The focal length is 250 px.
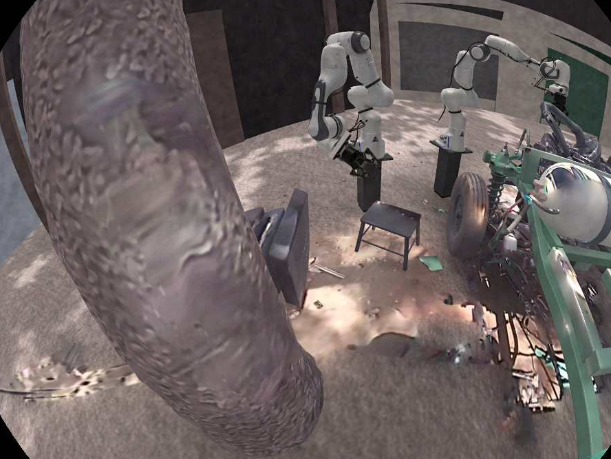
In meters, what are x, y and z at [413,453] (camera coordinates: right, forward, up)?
(0.316, 0.487, -0.671)

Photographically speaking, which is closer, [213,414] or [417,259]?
[213,414]

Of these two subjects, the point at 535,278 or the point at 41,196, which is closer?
the point at 41,196

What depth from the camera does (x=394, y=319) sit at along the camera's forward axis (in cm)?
91.2

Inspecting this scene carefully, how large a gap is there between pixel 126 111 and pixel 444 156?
5.463ft

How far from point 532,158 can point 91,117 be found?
125.5 centimetres

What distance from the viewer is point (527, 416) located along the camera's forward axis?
438 millimetres

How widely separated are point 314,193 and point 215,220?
4.807 ft

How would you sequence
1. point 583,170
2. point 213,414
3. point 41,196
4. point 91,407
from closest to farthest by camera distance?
point 41,196 → point 213,414 → point 583,170 → point 91,407

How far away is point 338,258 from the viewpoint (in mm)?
1239

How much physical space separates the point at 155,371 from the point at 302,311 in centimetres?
72.1

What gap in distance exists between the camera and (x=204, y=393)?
0.376 metres

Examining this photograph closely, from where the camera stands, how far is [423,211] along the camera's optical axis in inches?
57.67

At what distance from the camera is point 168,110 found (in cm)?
31.1

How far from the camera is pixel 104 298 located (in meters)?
0.299

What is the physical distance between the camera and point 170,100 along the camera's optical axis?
31.2 cm

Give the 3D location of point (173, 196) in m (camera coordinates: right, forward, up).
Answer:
(-0.189, 0.321, 0.048)
